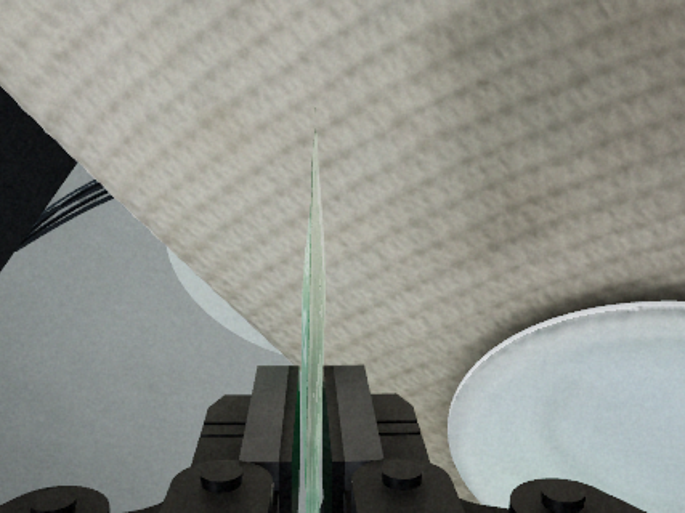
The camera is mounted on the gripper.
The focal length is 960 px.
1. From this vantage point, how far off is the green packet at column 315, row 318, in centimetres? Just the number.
16
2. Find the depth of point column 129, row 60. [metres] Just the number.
0.29
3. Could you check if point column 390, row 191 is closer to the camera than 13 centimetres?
No
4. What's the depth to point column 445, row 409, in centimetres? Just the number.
38
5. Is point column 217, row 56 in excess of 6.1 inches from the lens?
Yes
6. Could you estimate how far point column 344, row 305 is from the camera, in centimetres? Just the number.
35
